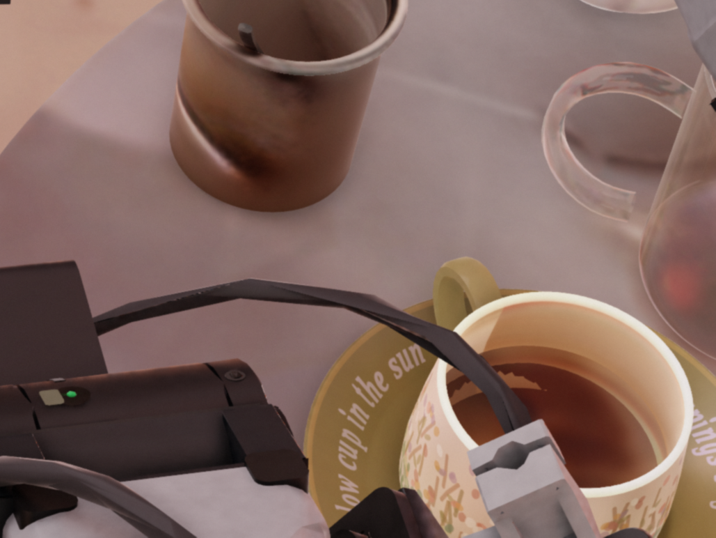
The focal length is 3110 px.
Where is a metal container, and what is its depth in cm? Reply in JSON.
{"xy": [260, 16], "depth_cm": 118.8}
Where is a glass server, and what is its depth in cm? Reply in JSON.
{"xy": [674, 244], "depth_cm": 113.4}
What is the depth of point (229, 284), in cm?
79.9
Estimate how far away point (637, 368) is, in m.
1.082
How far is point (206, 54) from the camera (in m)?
1.123
